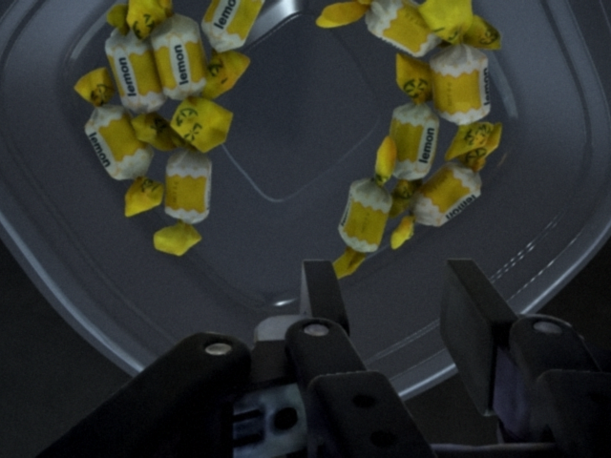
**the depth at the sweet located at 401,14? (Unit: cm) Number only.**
21.4

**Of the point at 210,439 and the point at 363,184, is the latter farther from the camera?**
Yes.

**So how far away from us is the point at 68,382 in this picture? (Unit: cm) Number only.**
26.8

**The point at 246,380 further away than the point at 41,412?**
No.

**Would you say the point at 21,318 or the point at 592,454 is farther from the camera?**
point at 21,318

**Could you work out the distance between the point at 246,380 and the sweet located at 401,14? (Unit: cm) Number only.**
13.9

